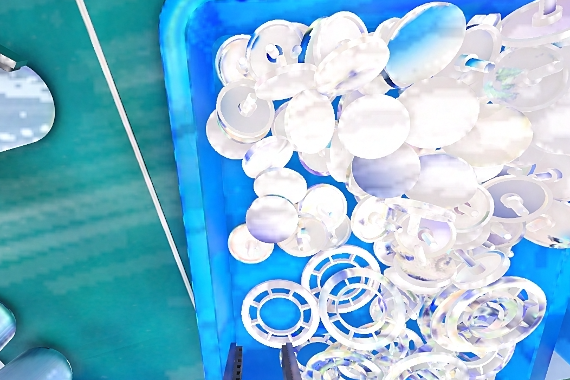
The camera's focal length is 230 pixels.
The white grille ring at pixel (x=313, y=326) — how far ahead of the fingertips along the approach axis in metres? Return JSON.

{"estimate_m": 0.033}

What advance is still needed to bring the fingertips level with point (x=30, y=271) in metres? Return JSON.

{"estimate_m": 0.031}

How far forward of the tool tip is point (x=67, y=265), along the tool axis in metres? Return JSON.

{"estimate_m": 0.030}

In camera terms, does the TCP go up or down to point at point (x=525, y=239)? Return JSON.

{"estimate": "up"}

